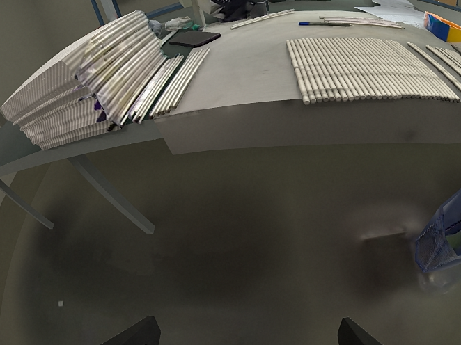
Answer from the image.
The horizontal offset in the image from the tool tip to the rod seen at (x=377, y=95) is 15 cm to the right.
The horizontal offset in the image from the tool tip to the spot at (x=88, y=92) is 22 cm to the left.
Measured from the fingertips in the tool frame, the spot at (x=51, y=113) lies 32 cm to the left, 13 cm up and 18 cm forward.
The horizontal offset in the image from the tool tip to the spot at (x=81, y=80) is 22 cm to the left.
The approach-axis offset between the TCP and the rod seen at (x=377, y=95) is 20 cm.
